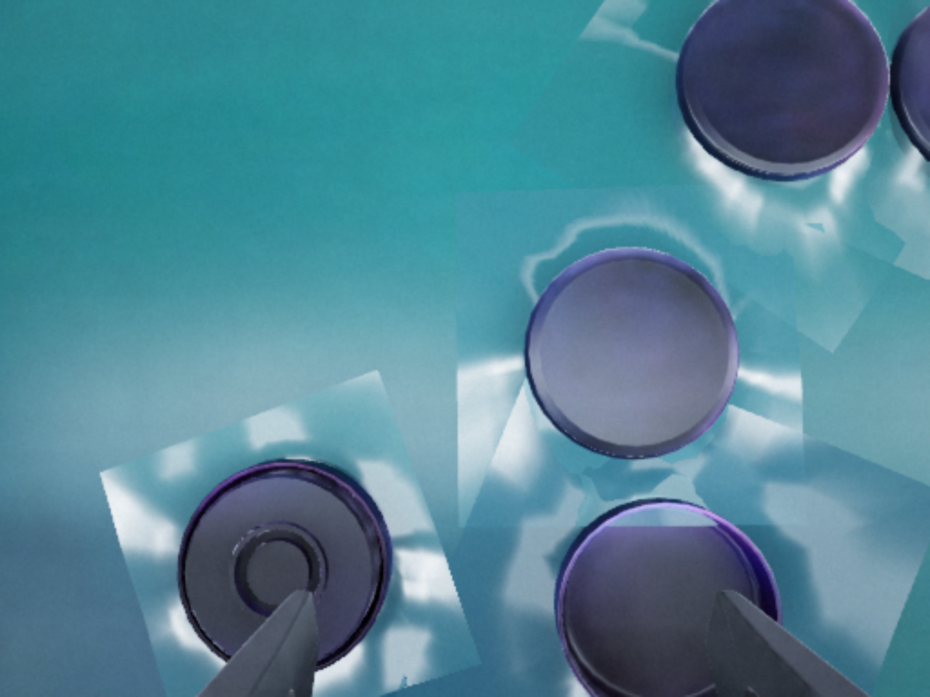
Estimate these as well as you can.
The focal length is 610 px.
(1) In the end effector's frame, what displacement reaches the wrapped black disc at 763,166?
A: left 3.2 in / up 2.3 in / forward 4.4 in
B: left 3.2 in / down 2.3 in / forward 4.4 in
C: right 3.2 in / up 2.3 in / forward 4.4 in
D: right 3.2 in / down 2.3 in / forward 4.4 in
Solution: C: right 3.2 in / up 2.3 in / forward 4.4 in
(2) how far sideways is the surface at 124,225 from the tool tip
A: right 4.7 in
B: left 4.7 in
Solution: B: left 4.7 in
(3) how far in front of the tool tip is the surface at 322,222, along the approach
A: 3.0 in
B: 4.7 in
Solution: B: 4.7 in
(4) Estimate depth: the surface at 128,245.
A: 7.8 in
B: 4.3 in
C: 14.1 in
Solution: A: 7.8 in
(5) Along the viewing direction, how far away is the surface at 124,225?
A: 4.8 in
B: 2.9 in
C: 7.8 in
Solution: C: 7.8 in
